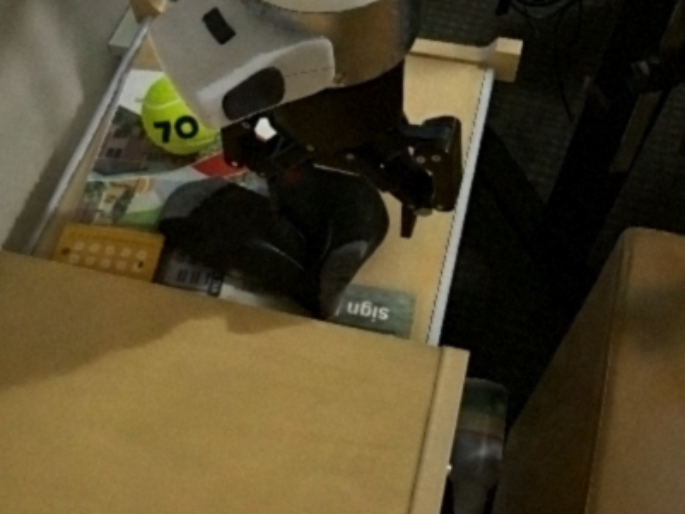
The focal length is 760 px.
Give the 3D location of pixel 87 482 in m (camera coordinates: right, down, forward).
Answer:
(-0.168, 0.149, 0.492)

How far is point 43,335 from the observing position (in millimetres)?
547

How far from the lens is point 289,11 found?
1.077 ft

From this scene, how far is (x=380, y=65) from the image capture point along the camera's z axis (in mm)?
362

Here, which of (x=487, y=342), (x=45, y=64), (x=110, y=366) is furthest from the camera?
(x=487, y=342)

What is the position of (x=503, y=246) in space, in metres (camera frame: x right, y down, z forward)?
(0.298, -0.018, 1.436)

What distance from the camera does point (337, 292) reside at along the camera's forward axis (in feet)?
1.80

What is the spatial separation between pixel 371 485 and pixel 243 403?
10.3 centimetres

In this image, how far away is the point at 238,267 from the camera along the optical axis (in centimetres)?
59.0

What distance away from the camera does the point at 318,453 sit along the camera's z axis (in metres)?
0.50

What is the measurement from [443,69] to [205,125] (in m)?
0.42

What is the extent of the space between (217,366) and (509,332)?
89.9 cm

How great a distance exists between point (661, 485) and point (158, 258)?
40.5cm

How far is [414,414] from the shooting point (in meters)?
0.51

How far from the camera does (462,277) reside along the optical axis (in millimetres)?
1404

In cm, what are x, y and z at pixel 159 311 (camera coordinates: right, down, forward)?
(-13.5, 4.0, 55.6)

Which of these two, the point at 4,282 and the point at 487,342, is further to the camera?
the point at 487,342

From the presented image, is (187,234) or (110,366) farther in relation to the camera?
(187,234)

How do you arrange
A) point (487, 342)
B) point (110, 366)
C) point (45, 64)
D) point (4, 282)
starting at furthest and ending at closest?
point (487, 342)
point (45, 64)
point (4, 282)
point (110, 366)

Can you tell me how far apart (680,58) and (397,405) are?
0.44 m

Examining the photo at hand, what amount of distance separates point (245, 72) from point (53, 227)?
370mm

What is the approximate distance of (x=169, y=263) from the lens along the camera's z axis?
612mm
